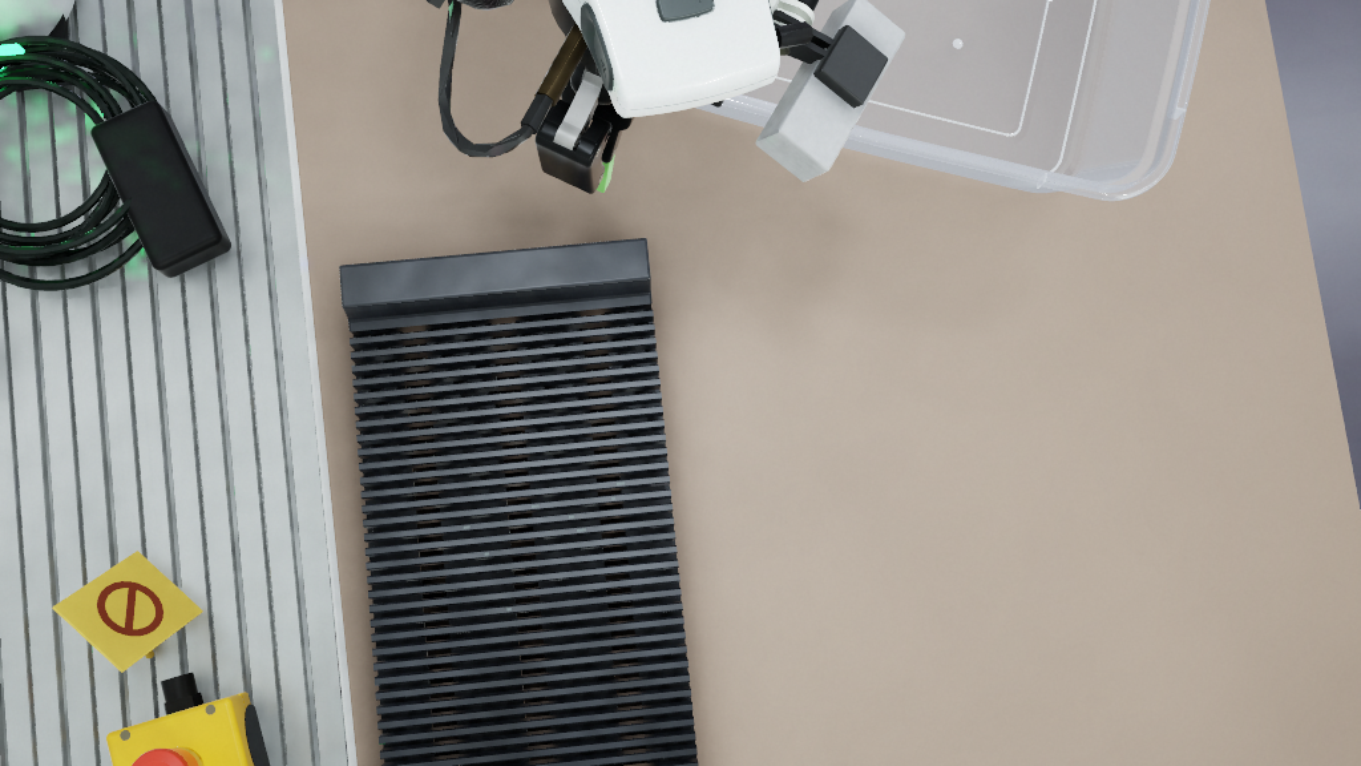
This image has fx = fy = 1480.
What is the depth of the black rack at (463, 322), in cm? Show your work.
Physical size: about 17.7 cm
Edge pixels: (367, 529), (670, 501)
Size in pixels = sqrt((670 - 367)^2 + (529 - 501)^2) = 304 px
Distance = focal length * physical size / size in pixels = 1480 * 17.7 / 304 = 86.2 cm
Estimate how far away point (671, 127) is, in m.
0.909
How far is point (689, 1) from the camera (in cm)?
53.9
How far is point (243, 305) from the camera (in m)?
1.020
